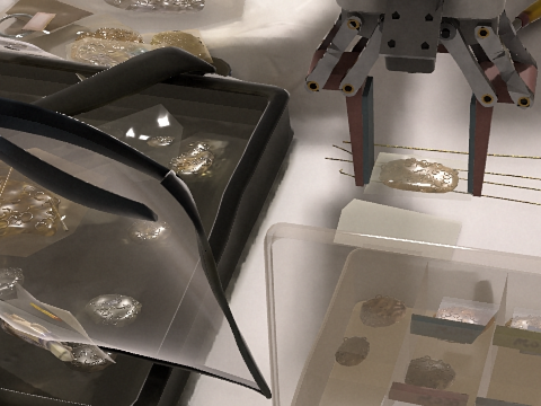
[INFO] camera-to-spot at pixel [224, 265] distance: 876 millimetres.
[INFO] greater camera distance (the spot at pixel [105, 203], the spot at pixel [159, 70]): The spot at pixel [159, 70].
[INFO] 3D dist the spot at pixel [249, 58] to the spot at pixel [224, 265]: 227 millimetres.
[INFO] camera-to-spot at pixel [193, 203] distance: 645 millimetres.
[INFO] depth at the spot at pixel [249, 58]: 1061 millimetres.
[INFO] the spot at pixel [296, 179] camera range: 958 millimetres.
